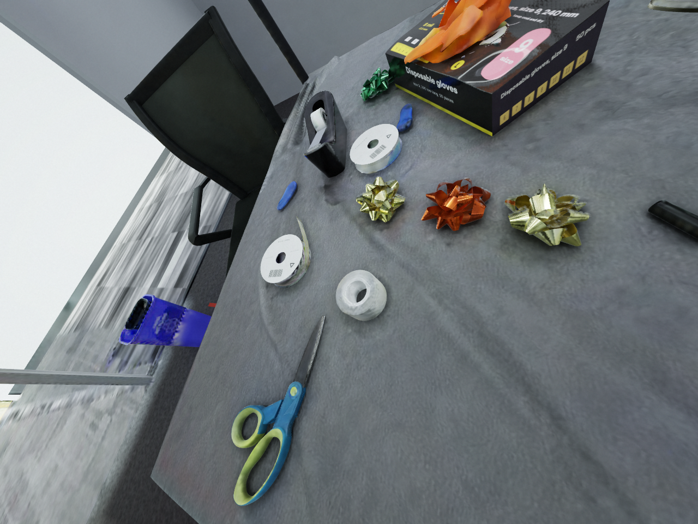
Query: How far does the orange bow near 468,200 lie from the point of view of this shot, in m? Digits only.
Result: 0.250
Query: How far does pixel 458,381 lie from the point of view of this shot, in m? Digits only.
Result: 0.211
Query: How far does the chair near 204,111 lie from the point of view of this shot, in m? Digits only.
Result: 0.839
